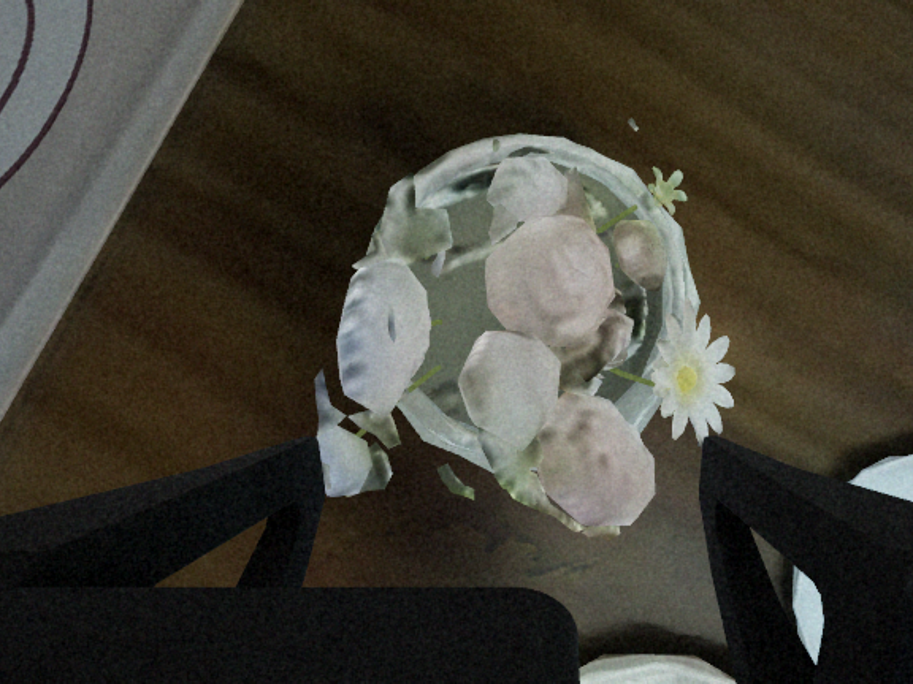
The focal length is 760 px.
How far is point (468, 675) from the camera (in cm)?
6.0
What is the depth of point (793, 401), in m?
0.294
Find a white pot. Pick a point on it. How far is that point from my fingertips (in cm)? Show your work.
Where the fingertips would meet: pixel (511, 464), depth: about 15.1 cm
White pot: pixel (582, 292), depth: about 18.0 cm
Forward = object depth - fingertip depth = 18.0 - 15.1 = 2.9 cm
Right of the fingertips: about 1.5 cm
Down from the fingertips: about -3.6 cm
Distance = sqrt(forward^2 + right^2 + down^2) = sqrt(2.9^2 + 1.5^2 + (-3.6)^2) = 4.9 cm
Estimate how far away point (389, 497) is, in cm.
29.4
